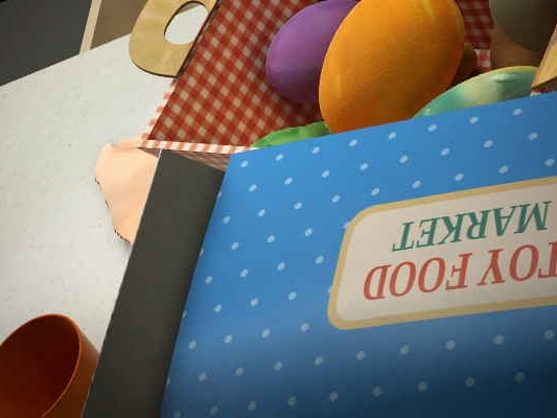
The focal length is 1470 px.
In camera coordinates, the spot at x=221, y=167 has a depth of 0.865 metres.
The spot at x=275, y=202 appears at a camera distance of 0.659 metres.
Along the camera's viewing axis, the spot at x=396, y=364 is 0.565 metres out.
The spot at x=245, y=403 is at a depth of 0.600 metres.
Measured from the camera, the spot at x=172, y=67 is 0.901 metres away.
The spot at x=141, y=78 sits 1.112 metres from the camera.
Seen from the camera, the spot at x=77, y=245 lies at a depth of 1.039 metres.
The spot at x=245, y=403 and the spot at x=221, y=167 sit about 0.285 metres from each other.
